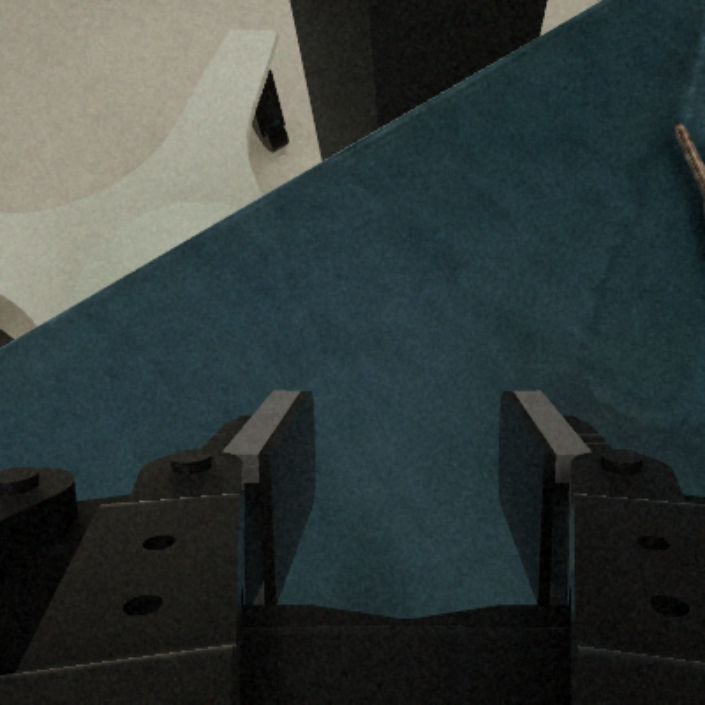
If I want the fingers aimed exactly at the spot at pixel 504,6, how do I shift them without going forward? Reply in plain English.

The gripper is lined up with the spot at pixel 504,6 once it moves 66mm right and 179mm up.

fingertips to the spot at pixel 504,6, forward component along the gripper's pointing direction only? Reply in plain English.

Measured along the approach axis, the fingertips are short of the spot at pixel 504,6 by 387mm.

